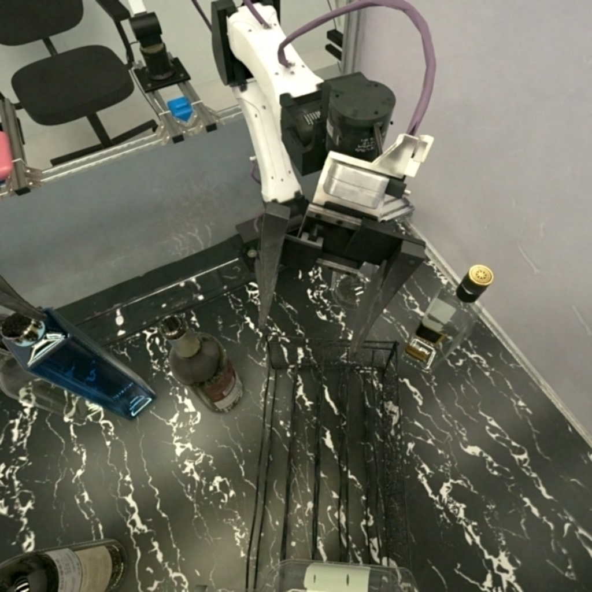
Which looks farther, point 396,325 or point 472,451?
point 396,325

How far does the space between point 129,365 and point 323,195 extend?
21.57 inches

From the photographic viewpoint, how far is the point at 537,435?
613 millimetres

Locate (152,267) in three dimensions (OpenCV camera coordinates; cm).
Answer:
(-31.1, -6.1, 79.7)

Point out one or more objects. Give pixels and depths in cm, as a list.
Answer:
- clear bottle (457, 322): 50.1 cm
- dark wine bottle (196, 367): 46.8 cm
- blue bottle (101, 376): 49.5 cm
- black wire wine rack (277, 343): 56.4 cm

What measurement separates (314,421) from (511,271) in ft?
1.485

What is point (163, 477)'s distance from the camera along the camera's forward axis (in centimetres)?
59.3

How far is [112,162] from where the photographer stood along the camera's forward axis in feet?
3.221

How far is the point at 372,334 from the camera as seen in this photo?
2.324 feet

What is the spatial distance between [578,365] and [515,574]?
340 millimetres

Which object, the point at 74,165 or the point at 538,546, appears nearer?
the point at 538,546

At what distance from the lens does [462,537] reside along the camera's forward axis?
21.47 inches

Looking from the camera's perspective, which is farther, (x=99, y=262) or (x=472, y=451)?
(x=99, y=262)

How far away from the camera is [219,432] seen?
626mm

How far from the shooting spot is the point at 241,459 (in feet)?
1.981

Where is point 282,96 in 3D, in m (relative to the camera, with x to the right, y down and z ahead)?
(-0.015, -0.223, 0.412)

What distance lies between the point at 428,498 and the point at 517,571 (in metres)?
0.143

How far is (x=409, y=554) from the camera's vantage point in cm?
41.3
